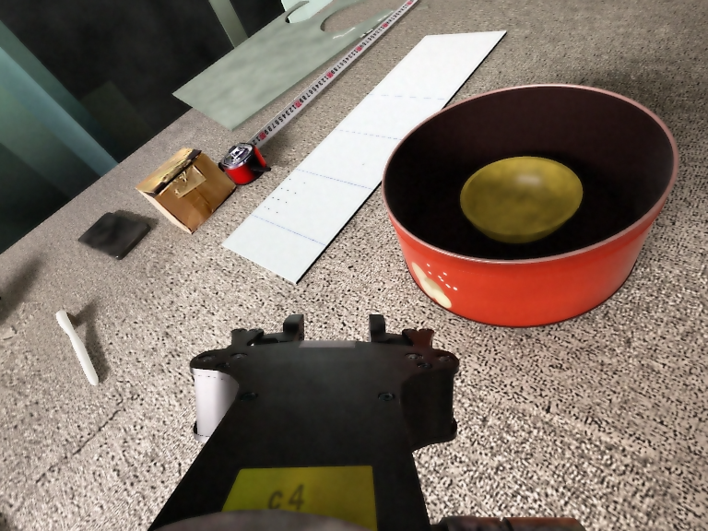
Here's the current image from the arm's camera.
How far forward is the white rectangular panel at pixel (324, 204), measured from the fingertips along where the gripper points?
A) 12in
B) 5in
C) 8in
Answer: A)
What lateral offset separates the small cardboard box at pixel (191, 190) from the gripper's fingertips?
A) right by 9in
B) left by 9in
Answer: B)
need to line up on the yellow bowl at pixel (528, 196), how much each way
A) right by 7in, then up by 3in
B) right by 7in, then down by 3in
C) left by 7in, then down by 3in
D) left by 7in, then up by 3in
Answer: A)
